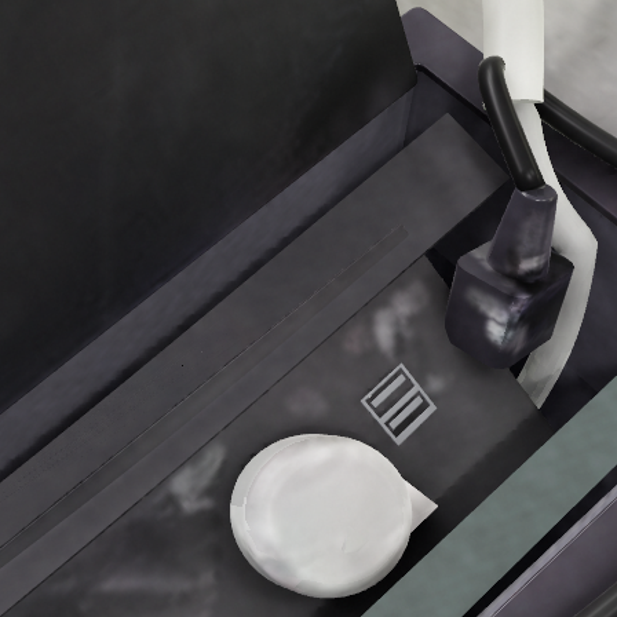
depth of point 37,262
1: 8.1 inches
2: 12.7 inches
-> 1
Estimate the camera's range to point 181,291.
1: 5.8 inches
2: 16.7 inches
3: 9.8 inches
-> 3
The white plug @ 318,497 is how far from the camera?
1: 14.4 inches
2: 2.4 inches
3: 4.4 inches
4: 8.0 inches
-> 4
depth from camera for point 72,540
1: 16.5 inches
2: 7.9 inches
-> 2
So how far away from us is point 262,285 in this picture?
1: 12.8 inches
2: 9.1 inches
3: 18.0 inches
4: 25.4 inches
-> 2
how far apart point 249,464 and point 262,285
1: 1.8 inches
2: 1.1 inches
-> 1
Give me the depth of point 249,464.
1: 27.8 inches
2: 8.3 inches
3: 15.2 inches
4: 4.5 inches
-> 2
